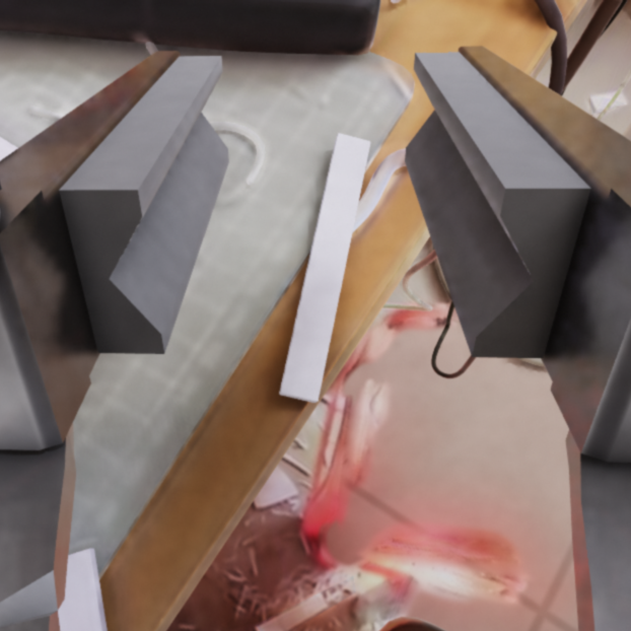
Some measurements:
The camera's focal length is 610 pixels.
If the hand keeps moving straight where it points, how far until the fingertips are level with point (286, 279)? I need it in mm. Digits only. 9
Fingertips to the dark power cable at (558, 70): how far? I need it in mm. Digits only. 101
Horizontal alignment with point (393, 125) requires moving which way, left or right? right
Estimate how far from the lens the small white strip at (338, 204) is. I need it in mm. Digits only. 145
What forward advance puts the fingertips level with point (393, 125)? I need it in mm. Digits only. 44
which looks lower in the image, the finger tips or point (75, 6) the finger tips
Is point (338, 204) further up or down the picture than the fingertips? down
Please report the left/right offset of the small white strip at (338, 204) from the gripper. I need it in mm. right by 6
